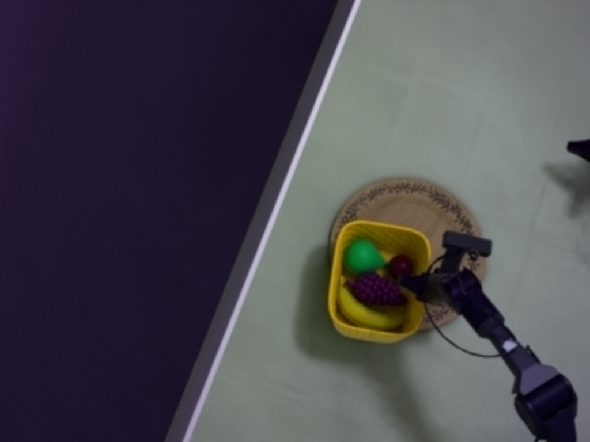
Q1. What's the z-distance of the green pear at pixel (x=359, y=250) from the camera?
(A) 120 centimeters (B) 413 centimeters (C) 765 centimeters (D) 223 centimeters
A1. B

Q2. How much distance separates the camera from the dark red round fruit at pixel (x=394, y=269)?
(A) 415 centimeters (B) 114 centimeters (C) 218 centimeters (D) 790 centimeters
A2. A

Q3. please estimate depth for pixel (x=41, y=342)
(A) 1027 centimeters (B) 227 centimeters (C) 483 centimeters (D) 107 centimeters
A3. C

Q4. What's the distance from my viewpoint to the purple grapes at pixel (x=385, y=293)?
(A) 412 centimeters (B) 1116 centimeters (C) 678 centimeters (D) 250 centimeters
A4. A

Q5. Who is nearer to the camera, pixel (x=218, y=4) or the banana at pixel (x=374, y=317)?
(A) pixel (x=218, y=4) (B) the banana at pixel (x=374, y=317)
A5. B

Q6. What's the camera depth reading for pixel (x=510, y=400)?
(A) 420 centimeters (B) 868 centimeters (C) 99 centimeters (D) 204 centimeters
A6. A

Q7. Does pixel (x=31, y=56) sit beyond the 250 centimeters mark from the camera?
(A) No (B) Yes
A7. B

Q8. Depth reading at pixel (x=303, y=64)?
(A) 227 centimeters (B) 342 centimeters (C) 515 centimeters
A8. C

